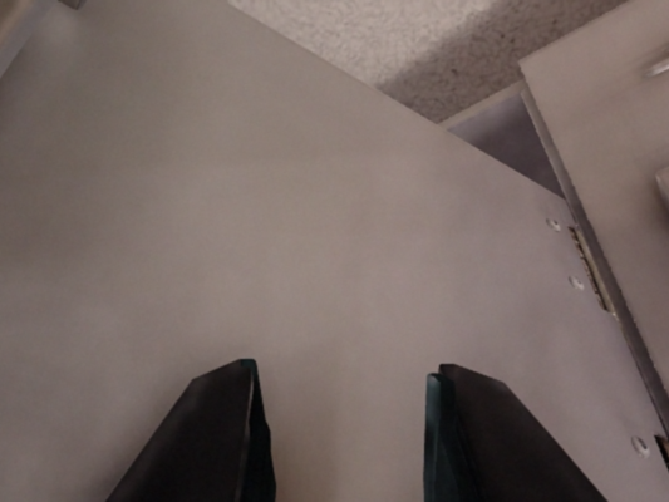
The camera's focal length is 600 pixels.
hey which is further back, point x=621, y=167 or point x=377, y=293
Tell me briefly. Probably point x=621, y=167.
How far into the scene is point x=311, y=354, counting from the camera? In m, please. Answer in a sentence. The camera is 0.124 metres from point x=311, y=354.
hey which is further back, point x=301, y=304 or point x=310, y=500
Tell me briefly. Point x=301, y=304.
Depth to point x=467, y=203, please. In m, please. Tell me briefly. Somewhere near 0.208 metres.
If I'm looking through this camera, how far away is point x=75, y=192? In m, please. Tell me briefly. 0.116 metres, roughly.
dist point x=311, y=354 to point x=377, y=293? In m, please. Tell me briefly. Close to 0.031 metres.
